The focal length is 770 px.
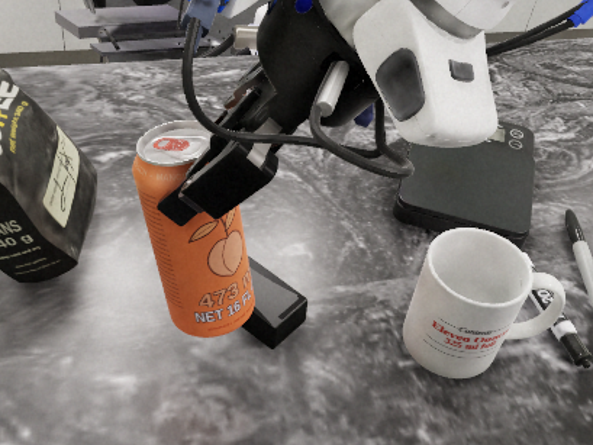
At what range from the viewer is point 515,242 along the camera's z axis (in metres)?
0.727

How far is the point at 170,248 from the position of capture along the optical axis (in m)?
0.519

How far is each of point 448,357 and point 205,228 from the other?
22.9 cm

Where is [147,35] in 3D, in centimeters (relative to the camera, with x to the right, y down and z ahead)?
(-26.0, -32.6, 134.5)

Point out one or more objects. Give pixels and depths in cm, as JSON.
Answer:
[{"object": "white mug", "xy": [487, 267], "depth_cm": 63.3}]

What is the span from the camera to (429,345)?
0.609 metres

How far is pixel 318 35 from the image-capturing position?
0.394 meters

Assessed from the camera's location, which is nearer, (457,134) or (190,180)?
(457,134)

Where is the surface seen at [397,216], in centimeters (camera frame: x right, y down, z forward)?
(9.8, -0.6, 74.6)

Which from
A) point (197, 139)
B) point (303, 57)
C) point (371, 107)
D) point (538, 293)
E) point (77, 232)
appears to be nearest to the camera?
point (303, 57)

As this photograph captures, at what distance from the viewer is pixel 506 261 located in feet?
2.020

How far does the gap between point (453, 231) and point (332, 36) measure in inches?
10.44

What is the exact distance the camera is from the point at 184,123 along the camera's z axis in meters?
0.525

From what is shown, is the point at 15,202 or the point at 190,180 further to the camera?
the point at 15,202

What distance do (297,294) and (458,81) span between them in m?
0.297

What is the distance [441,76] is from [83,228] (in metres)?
0.389

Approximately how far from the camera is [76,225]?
25.18 inches

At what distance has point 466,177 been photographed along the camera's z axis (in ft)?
2.513
